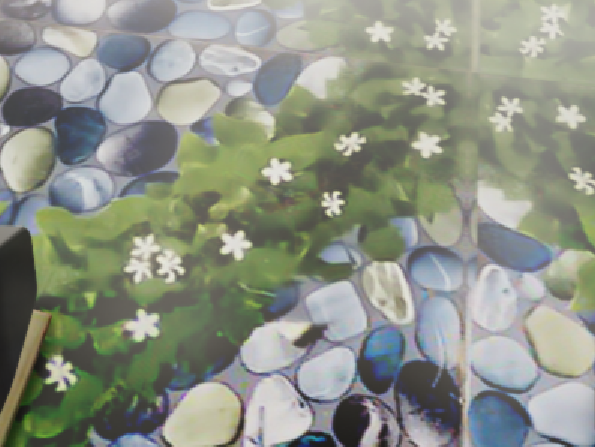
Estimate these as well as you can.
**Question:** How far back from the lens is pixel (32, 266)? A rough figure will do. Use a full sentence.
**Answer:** In this image, the depth of pixel (32, 266) is roughly 11 cm.

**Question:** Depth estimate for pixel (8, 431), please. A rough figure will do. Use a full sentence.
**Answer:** Pixel (8, 431) sits 52 cm from the camera.

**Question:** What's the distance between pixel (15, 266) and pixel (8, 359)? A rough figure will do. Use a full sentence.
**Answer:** The direct distance between pixel (15, 266) and pixel (8, 359) works out to 1 cm.

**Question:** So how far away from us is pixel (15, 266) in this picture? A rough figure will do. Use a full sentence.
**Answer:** Pixel (15, 266) is at a depth of 10 cm.

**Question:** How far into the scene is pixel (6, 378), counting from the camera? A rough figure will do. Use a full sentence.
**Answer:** The z-distance from the camera to pixel (6, 378) is 10 cm.

